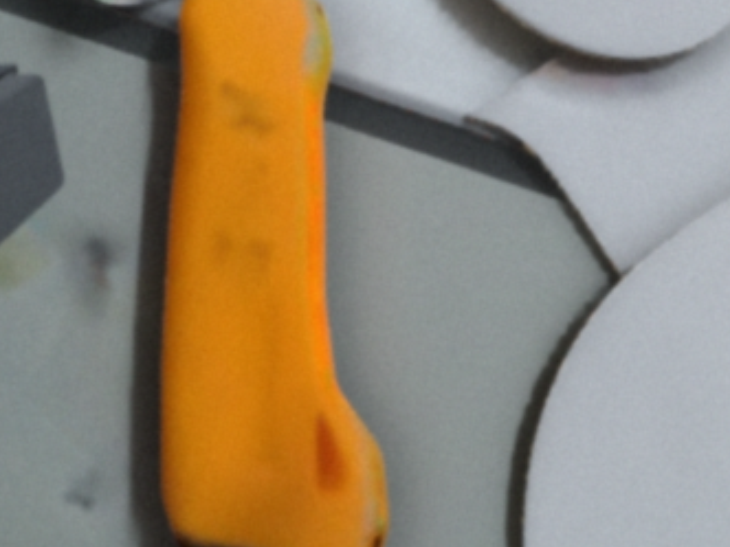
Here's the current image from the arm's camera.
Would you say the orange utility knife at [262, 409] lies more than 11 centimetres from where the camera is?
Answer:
yep
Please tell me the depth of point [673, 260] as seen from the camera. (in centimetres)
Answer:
~22.8 centimetres
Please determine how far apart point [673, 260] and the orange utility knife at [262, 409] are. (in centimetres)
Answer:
~9.5 centimetres
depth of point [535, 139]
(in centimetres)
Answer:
~24.1 centimetres
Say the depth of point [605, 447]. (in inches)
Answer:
~9.0 inches
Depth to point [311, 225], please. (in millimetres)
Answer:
~227 millimetres
